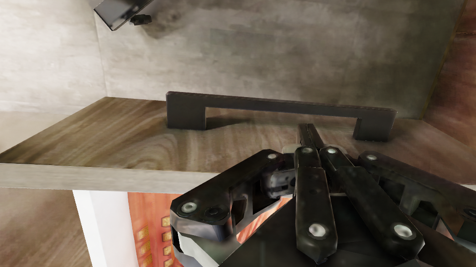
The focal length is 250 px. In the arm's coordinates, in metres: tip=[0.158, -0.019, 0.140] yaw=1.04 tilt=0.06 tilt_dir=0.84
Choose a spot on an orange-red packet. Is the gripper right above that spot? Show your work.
Orange-red packet: pixel (150, 219)
Where the gripper would land: (289, 106)
Offset right in the picture ~ -0.160 m
Offset up in the picture ~ -0.153 m
Picture right, in the arm's axes = (cos(yaw), sin(yaw)) = (cos(1.04), sin(1.04)) = (0.506, 0.862)
Picture up, in the arm's axes = (-sin(yaw), cos(yaw)) = (-0.862, 0.506)
Move = offset right * picture right + offset up * picture up = -0.160 * (0.506, 0.862) + (-0.153) * (-0.862, 0.506) = (0.051, -0.215) m
Target = tip + move = (0.158, -0.019) + (0.051, -0.215) = (0.209, -0.234) m
Length of the move = sqrt(0.051**2 + (-0.215)**2) = 0.221 m
Lined up (within 0.02 m)? 0.221 >= 0.02, so no
